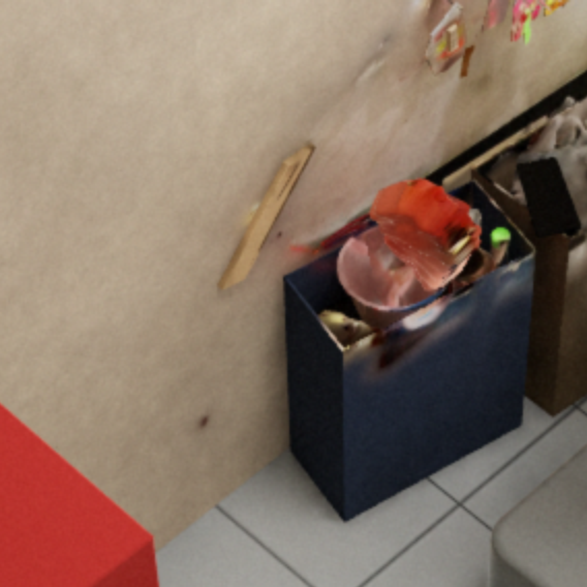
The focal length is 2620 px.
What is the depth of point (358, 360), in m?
4.390
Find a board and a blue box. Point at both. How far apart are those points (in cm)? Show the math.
Board: pixel (255, 240), depth ≈ 427.9 cm
Blue box: pixel (395, 435), depth ≈ 463.5 cm
Difference in the image plane ≈ 38.5 cm
Depth difference = 463.5 - 427.9 = 35.6 cm
Distance = sqrt(difference in the image plane^2 + depth difference^2) = sqrt(38.5^2 + 35.6^2) = 52.4 cm
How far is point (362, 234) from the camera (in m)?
4.471
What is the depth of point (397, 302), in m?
4.556
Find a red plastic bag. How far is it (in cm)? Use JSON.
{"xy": [410, 213], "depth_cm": 414.1}
